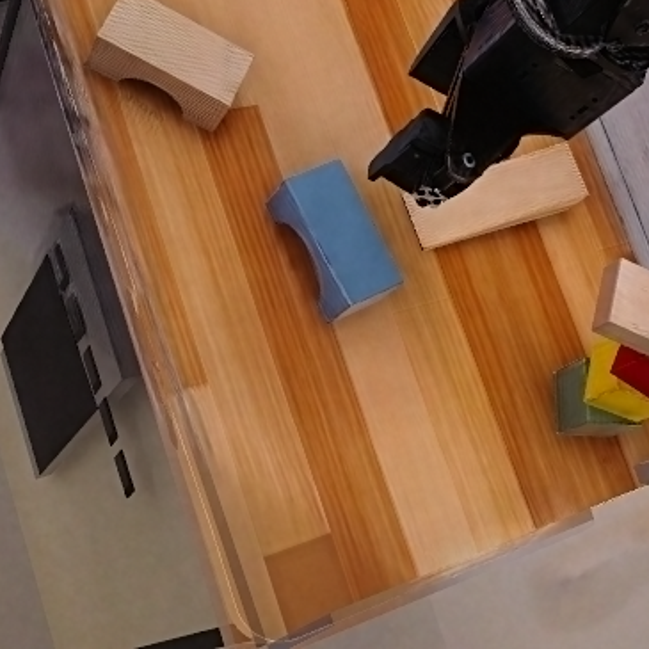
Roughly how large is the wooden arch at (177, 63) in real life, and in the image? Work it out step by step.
True size ≈ 6.1 cm
Edges: (103, 24), (236, 95)
Apparent size = √((236 - 103)² + (95 - 24)²) = 151 px
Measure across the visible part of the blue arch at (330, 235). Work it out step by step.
True size ≈ 6.3 cm
Edges: (299, 174), (367, 305)
Apparent size = √((367 - 299)² + (305 - 174)²) = 148 px
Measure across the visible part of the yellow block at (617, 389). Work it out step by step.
True size ≈ 3.5 cm
Edges: (590, 359), (644, 419)
Apparent size = √((644 - 590)² + (419 - 359)²) = 81 px
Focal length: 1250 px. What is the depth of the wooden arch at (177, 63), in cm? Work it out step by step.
Distance from the camera = focal length · true size / apparent size = 1250 · 6.1 / 151 = 50.5 cm
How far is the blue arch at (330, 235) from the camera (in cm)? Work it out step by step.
Distance from the camera = focal length · true size / apparent size = 1250 · 6.3 / 148 = 53.2 cm
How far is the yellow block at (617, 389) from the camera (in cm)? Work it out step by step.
Distance from the camera = focal length · true size / apparent size = 1250 · 3.5 / 81 = 54.0 cm
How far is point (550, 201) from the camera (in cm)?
60.0
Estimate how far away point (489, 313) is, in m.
0.585
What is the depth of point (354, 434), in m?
0.535
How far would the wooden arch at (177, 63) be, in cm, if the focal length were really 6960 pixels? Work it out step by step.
Distance from the camera = focal length · true size / apparent size = 6960 · 6.1 / 151 = 281.2 cm
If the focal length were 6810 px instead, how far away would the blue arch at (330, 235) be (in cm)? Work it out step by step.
Distance from the camera = focal length · true size / apparent size = 6810 · 6.3 / 148 = 289.9 cm
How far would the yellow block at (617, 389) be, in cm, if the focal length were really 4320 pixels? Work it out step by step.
Distance from the camera = focal length · true size / apparent size = 4320 · 3.5 / 81 = 186.7 cm
